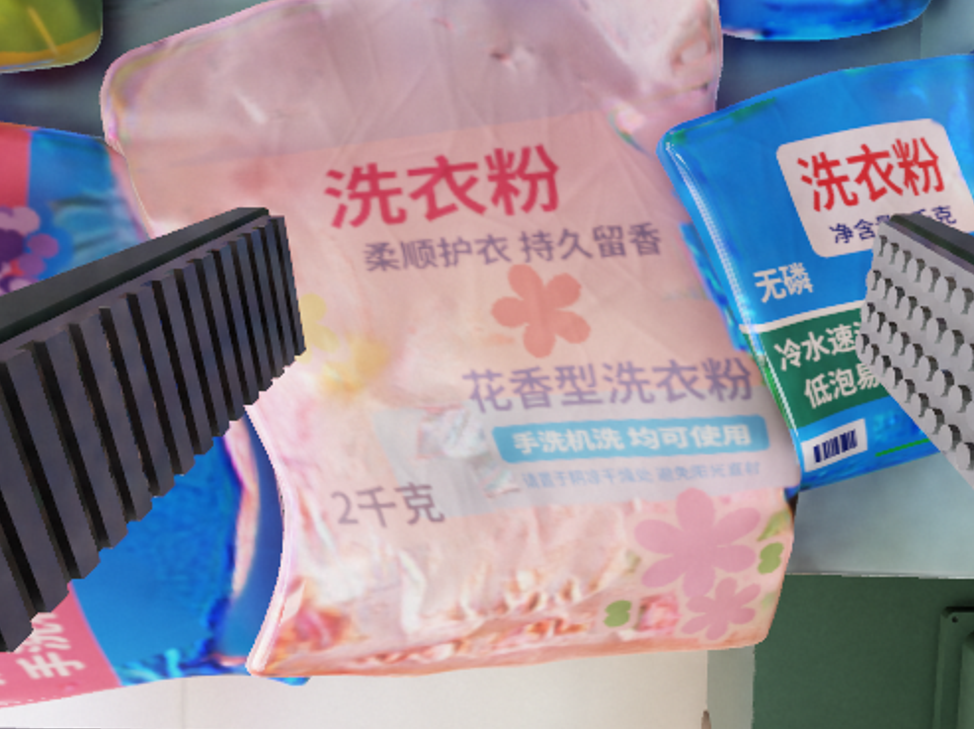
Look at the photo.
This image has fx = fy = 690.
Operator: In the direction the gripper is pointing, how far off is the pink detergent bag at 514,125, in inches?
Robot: 7.9 in
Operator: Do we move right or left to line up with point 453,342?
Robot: Left
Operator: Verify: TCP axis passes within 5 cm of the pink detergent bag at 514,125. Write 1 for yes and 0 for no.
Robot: 1
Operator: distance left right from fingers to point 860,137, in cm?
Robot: Right by 12.1 cm
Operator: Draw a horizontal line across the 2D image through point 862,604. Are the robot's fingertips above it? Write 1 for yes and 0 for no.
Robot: 1
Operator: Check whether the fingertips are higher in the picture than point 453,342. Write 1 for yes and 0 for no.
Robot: 1
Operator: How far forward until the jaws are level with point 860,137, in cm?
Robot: 20.4 cm
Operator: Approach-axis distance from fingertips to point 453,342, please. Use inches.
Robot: 6.0 in
